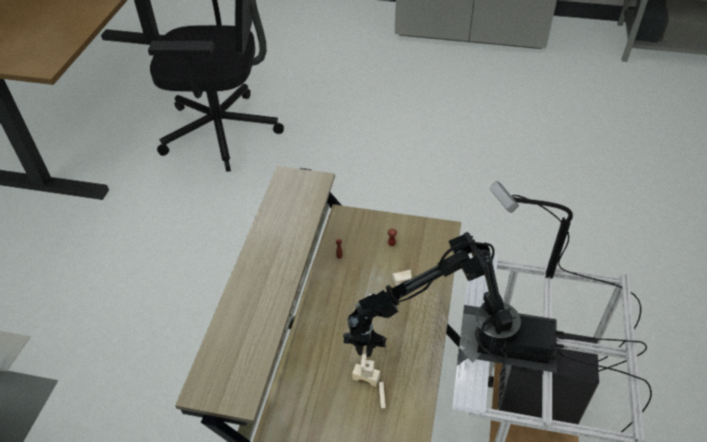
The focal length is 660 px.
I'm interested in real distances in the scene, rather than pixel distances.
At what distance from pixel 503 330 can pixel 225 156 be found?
1.94 metres

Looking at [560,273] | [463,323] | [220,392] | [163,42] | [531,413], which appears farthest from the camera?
[163,42]

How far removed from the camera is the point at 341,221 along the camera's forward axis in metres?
2.01

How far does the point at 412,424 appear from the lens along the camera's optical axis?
5.113 ft

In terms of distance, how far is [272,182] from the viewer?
1.94 meters

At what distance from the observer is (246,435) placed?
5.076ft

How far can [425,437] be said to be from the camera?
153.5cm

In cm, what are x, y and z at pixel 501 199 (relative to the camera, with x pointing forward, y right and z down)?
(157.9, 35.3, -5.2)

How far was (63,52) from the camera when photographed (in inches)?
104.77

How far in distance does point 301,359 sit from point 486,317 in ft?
1.57

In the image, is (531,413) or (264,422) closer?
(264,422)

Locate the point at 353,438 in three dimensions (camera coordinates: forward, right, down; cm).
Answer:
(153.6, 0.1, 50.6)

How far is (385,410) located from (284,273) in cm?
42.3

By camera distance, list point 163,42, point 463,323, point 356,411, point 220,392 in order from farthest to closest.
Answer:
point 163,42 → point 463,323 → point 356,411 → point 220,392

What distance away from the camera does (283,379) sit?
1.65m

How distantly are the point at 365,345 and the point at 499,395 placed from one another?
0.80 meters

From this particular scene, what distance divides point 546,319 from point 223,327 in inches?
31.80

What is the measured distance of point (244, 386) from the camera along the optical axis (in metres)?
1.49

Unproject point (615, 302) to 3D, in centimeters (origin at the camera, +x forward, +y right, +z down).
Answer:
(194.1, 77.0, 23.9)

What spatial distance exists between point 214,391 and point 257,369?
4.20 inches

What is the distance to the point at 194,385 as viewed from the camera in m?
1.49

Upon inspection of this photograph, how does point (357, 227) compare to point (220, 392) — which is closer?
point (220, 392)

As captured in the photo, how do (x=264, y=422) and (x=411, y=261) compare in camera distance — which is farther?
(x=411, y=261)
